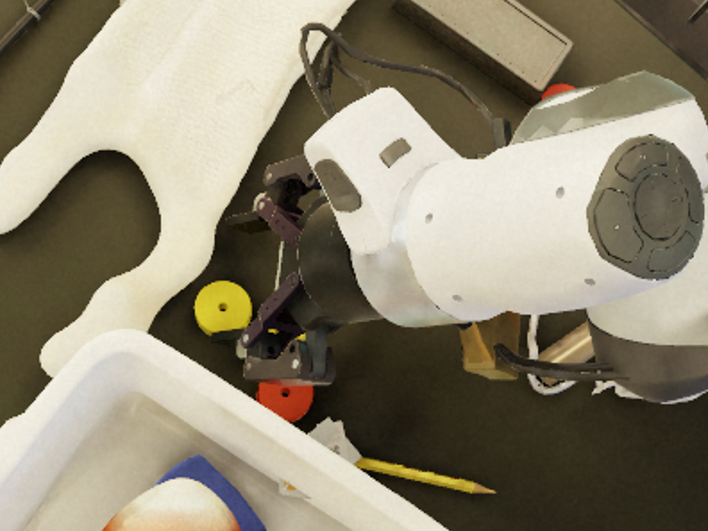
Input: Depth estimate for the white cloth located at x=149, y=88, please. Report lengths in millimetres.
Output: roughly 845mm
Input: The grey block located at x=531, y=52 is how far from the point at x=244, y=136, in millimetres?
Output: roughly 215mm
Input: Please compute the straight-line distance between the white cloth located at x=149, y=88 and the point at x=315, y=313. Report lengths in millimetres.
Output: roughly 216mm
Input: Of the grey block located at x=531, y=52 and the point at x=315, y=313, which is a longer way from the camera?
Output: the grey block located at x=531, y=52
Input: At what distance from the camera does the point at x=301, y=446 appear, in millimetres?
Output: roughly 726mm
Input: what is distance of the point at x=615, y=270 to the camera
Report lengths in millimetres.
Output: roughly 554mm
Input: Who's closer to the camera, the point at x=637, y=444 or the point at x=698, y=360?
Output: the point at x=698, y=360
Input: Say the depth of the point at x=29, y=272. Report lengths in millimetres.
Output: roughly 835mm
